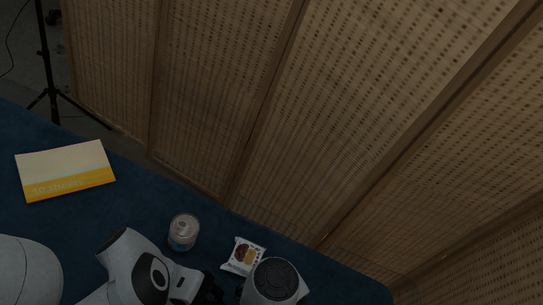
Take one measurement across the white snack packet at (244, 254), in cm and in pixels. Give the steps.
Physical size: about 9.4 cm
Endpoints: (235, 273), (251, 241)
Size in the image = sqrt((251 - 235)^2 + (273 - 241)^2) = 36 px
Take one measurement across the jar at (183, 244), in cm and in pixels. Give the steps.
Physical size: about 6.2 cm
Endpoints: (167, 241), (192, 247)
Size in the image = sqrt((192 - 167)^2 + (247 - 241)^2) = 26 px
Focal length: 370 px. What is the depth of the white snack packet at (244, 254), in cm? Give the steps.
Distance = focal length * physical size / size in the image = 370 * 9.4 / 36 = 96.6 cm
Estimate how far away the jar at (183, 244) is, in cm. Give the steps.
Distance = focal length * physical size / size in the image = 370 * 6.2 / 26 = 88.2 cm
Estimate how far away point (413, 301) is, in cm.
164.8
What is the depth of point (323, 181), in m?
1.379
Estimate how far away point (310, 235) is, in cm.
157.6
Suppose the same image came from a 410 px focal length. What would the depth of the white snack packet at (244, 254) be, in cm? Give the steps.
Distance = focal length * physical size / size in the image = 410 * 9.4 / 36 = 107.1 cm
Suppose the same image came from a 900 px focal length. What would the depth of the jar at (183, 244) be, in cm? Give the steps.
Distance = focal length * physical size / size in the image = 900 * 6.2 / 26 = 214.6 cm
